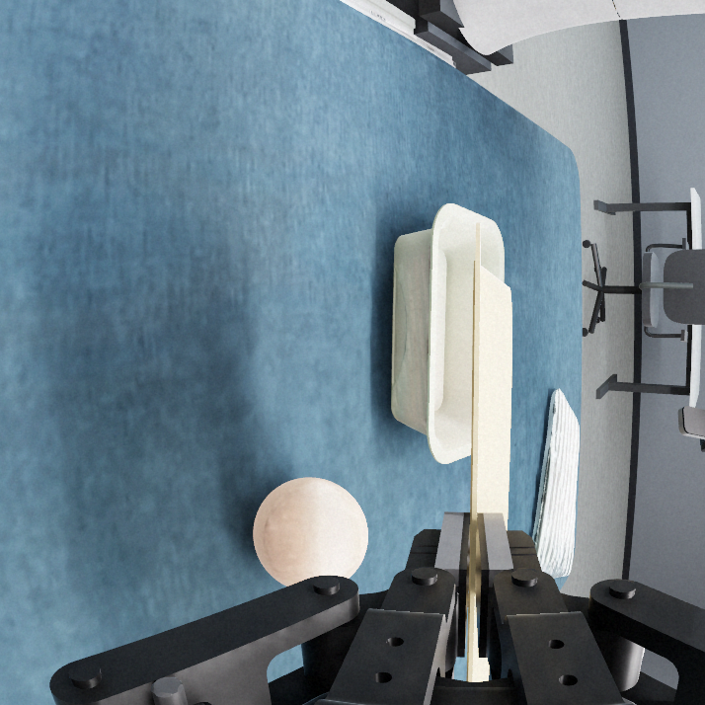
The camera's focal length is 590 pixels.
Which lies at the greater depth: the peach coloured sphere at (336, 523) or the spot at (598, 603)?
The peach coloured sphere at (336, 523).

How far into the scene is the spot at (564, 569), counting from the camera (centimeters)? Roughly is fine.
Roughly 83 centimeters.

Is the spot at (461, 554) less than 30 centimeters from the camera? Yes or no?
Yes.

